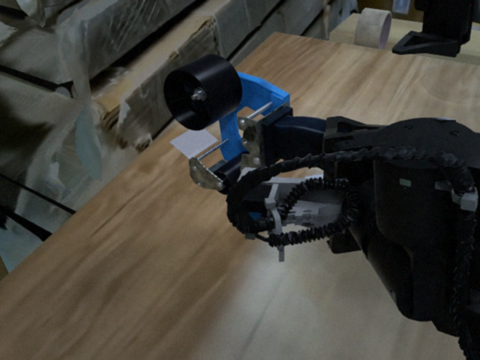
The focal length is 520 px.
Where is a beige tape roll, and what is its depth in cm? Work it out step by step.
Location: (370, 24)
Endpoints: (370, 47), (376, 9)
Size in pixels = sqrt((376 - 370)^2 + (47 - 9)^2) = 38 px
Physical size ≈ 7.5 cm
Distance = focal length * physical size / size in pixels = 520 * 7.5 / 38 = 102.6 cm
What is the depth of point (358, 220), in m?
0.385
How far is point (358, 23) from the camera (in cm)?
101.2
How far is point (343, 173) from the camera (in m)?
0.404
